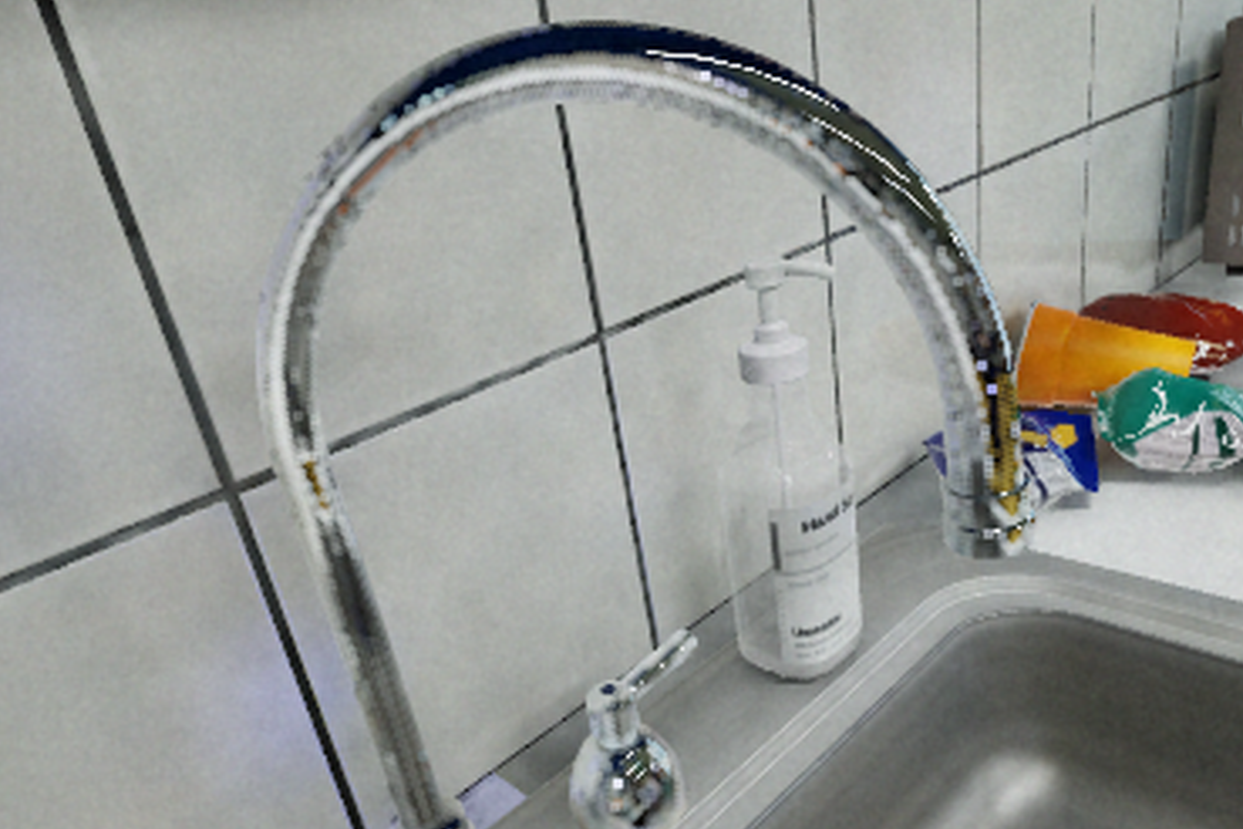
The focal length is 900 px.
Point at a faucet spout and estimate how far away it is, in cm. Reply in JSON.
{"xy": [520, 65], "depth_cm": 21.0}
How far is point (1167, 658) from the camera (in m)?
0.49
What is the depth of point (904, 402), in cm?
68.7
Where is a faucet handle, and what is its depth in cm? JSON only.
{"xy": [618, 719], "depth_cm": 40.6}
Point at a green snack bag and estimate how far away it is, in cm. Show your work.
Location: (1241, 419)
Edge pixels: (1194, 377), (1194, 470)
Size in pixels = 470 − 377 = 93 px
Real size ≈ 6.4 cm
Depth = focal length × real size / size in pixels = 900 × 6.4 / 93 = 61.9 cm
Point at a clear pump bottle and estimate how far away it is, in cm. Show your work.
Location: (813, 601)
Edge pixels: (766, 256), (801, 677)
Size in pixels = √((801 − 766)² + (677 − 256)²) = 422 px
Real size ≈ 22.4 cm
Depth = focal length × real size / size in pixels = 900 × 22.4 / 422 = 47.8 cm
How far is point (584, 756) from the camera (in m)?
0.42
